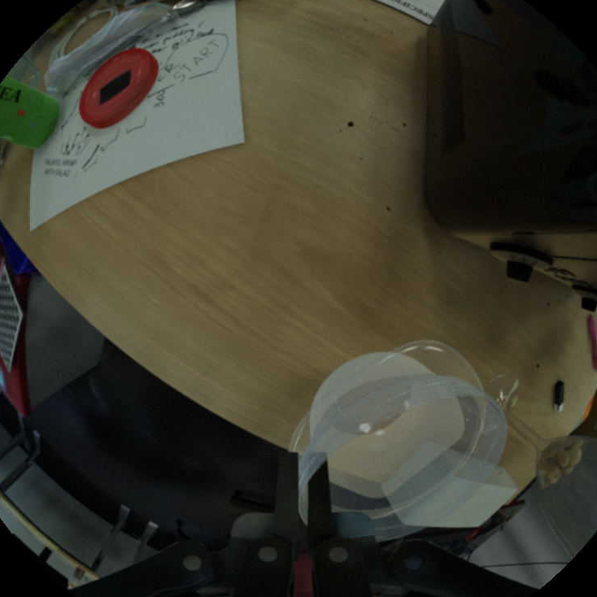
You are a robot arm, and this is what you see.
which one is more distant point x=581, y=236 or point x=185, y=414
point x=185, y=414
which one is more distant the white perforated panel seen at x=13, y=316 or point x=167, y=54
the white perforated panel seen at x=13, y=316
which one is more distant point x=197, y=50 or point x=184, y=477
point x=184, y=477
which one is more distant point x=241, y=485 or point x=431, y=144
point x=241, y=485
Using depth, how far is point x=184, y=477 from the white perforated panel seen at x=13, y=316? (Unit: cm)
126.9 centimetres
